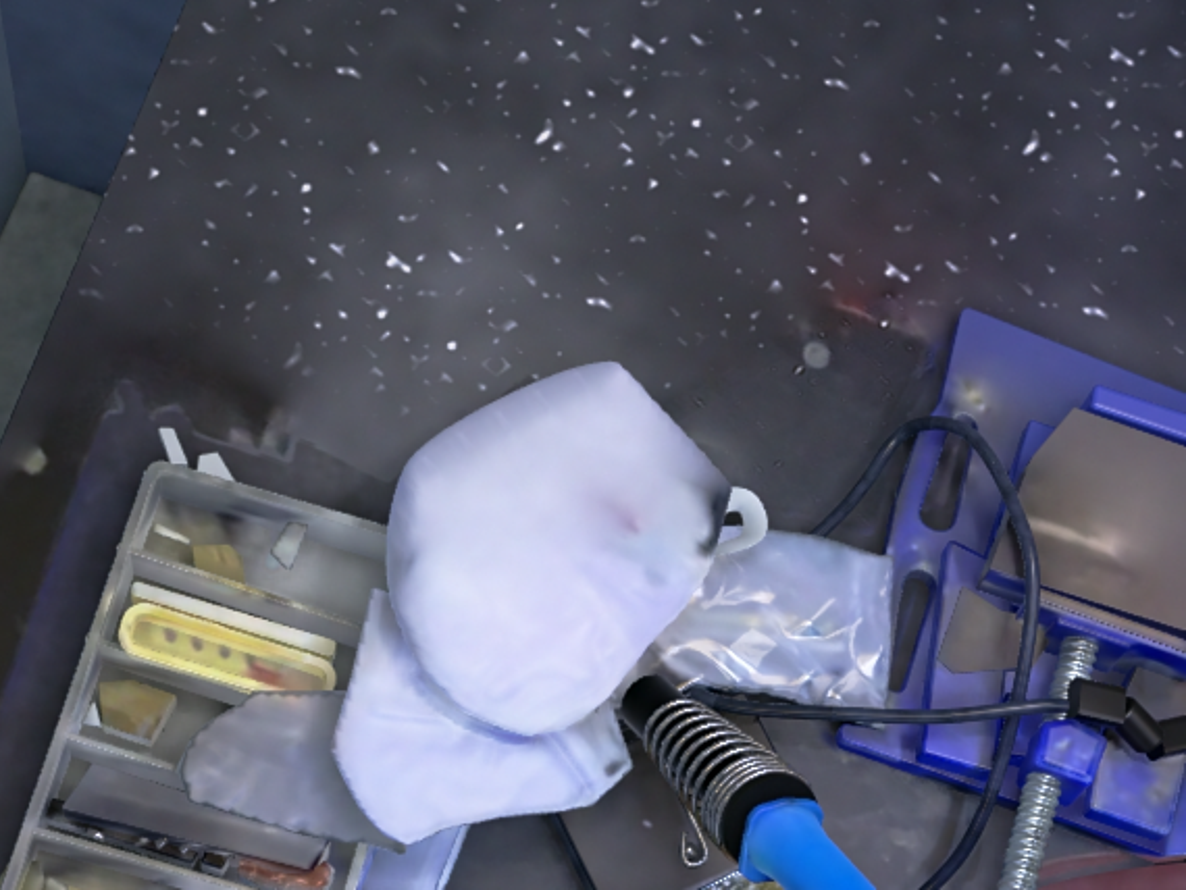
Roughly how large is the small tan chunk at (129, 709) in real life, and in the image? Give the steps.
True size ≈ 2.5 cm
Edges: (99, 700), (165, 721)
Size in the image = √((165 − 99)² + (721 − 700)²) = 69 px
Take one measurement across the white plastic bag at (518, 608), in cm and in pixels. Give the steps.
True size ≈ 10.0 cm
Edges: (387, 534), (628, 671)
Size in the image = √((628 − 387)² + (671 − 534)²) = 277 px
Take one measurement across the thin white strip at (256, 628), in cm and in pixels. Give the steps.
True size ≈ 7.7 cm
Edges: (131, 590), (334, 652)
Size in the image = √((334 − 131)² + (652 − 590)²) = 212 px
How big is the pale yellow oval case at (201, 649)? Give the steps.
True size ≈ 7.8 cm
Edges: (121, 624), (327, 690)
Size in the image = √((327 − 121)² + (690 − 624)²) = 216 px
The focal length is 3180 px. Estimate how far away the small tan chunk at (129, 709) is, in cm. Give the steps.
Distance = focal length × true size ÷ size in the image = 3180 × 2.5 ÷ 69 = 115.2 cm
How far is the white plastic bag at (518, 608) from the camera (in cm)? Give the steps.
Distance = focal length × true size ÷ size in the image = 3180 × 10.0 ÷ 277 = 114.8 cm
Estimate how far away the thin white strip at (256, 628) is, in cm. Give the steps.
Distance = focal length × true size ÷ size in the image = 3180 × 7.7 ÷ 212 = 115.5 cm
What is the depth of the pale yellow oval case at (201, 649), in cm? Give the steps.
Distance = focal length × true size ÷ size in the image = 3180 × 7.8 ÷ 216 = 114.8 cm
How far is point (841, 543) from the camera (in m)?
1.204
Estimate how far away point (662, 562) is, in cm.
113.4
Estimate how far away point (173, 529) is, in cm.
119.9
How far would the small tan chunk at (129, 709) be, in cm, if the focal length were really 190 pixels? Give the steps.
Distance = focal length × true size ÷ size in the image = 190 × 2.5 ÷ 69 = 6.9 cm
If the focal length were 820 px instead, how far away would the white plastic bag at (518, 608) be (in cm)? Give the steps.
Distance = focal length × true size ÷ size in the image = 820 × 10.0 ÷ 277 = 29.6 cm
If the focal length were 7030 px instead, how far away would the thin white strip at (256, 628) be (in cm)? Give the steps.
Distance = focal length × true size ÷ size in the image = 7030 × 7.7 ÷ 212 = 255.3 cm
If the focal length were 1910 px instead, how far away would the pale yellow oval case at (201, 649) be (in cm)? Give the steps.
Distance = focal length × true size ÷ size in the image = 1910 × 7.8 ÷ 216 = 69.0 cm
